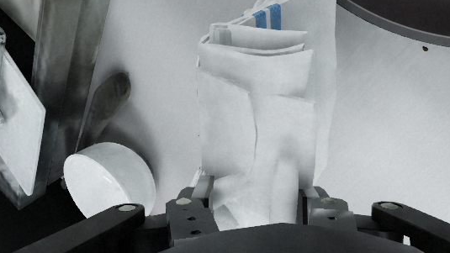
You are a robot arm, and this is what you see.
**Question:** Which direction, left or right, aligns the end effector with the white board at column 8, row 89?
**Answer:** Left.

**Question:** From the hand camera, give the white board at column 8, row 89's vertical offset from the gripper centerline.
**Answer:** Up by 3.8 cm.

**Question:** How far away along the pointing direction is the white board at column 8, row 89 from the gripper fingertips?
**Answer:** 26.3 cm.

